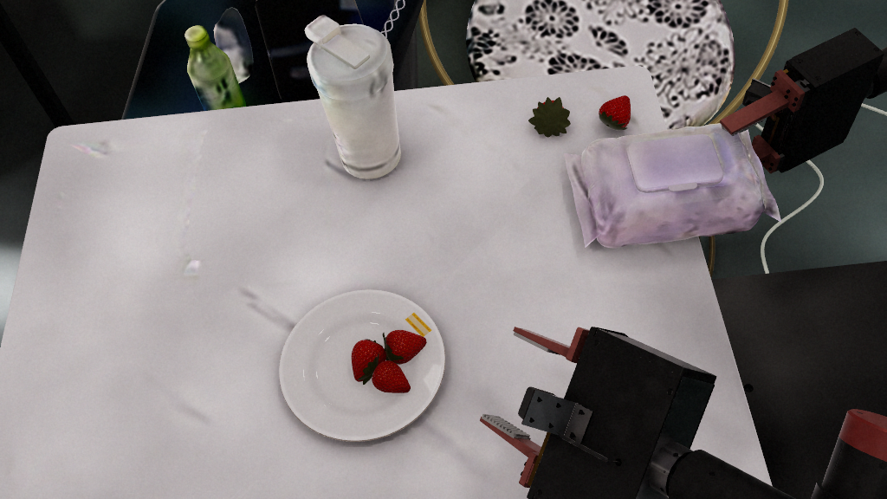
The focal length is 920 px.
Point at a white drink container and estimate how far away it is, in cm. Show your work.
Location: (373, 119)
Edges: (333, 137), (397, 123)
Size in pixels = sqrt((397 - 333)**2 + (137 - 123)**2) = 66 px
True size ~ 6.8 cm
Depth = focal length * true size / size in pixels = 920 * 6.8 / 66 = 94.8 cm
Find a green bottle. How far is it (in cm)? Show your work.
Location: (221, 91)
Edges: (194, 86), (233, 71)
Size in pixels = sqrt((233 - 194)**2 + (86 - 71)**2) = 42 px
True size ~ 6.2 cm
Depth = focal length * true size / size in pixels = 920 * 6.2 / 42 = 135.8 cm
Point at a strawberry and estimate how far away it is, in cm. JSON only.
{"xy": [613, 115], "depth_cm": 98.9}
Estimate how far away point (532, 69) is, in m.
1.42
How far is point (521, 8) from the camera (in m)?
1.48
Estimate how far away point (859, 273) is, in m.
1.39
